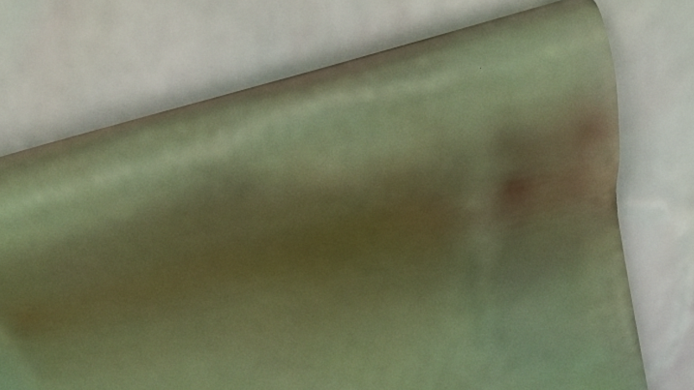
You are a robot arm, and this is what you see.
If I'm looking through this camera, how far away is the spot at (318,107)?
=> Approx. 23.2 centimetres.
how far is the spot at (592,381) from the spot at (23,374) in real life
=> Approx. 25.6 centimetres.
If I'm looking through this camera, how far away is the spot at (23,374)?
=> Approx. 28.6 centimetres.
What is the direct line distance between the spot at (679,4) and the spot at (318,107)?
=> Approx. 13.5 centimetres.
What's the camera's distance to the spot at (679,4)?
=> Approx. 25.1 centimetres.
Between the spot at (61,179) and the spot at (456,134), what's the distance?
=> Approx. 14.3 centimetres.
